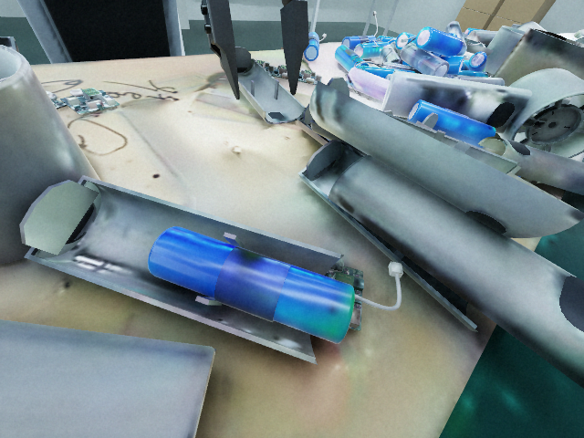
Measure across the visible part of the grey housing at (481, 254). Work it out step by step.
True span ≈ 2.7 cm
Opposite edges: (454, 291), (498, 232)
Apparent span = sqrt((498 - 454)^2 + (291 - 232)^2) = 74 px
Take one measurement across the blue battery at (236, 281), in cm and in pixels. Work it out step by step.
True span ≈ 7.9 cm
Opposite edges: (148, 267), (398, 308)
Apparent span = sqrt((398 - 148)^2 + (308 - 267)^2) = 253 px
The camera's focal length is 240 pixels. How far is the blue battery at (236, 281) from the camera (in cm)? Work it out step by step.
Depth = focal length * true span / apparent span = 240 * 7.9 / 253 = 7.5 cm
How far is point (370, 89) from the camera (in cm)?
22.9
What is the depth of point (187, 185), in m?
0.12
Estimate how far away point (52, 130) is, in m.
0.08
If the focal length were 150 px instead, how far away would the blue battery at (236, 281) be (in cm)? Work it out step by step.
Depth = focal length * true span / apparent span = 150 * 7.9 / 253 = 4.7 cm
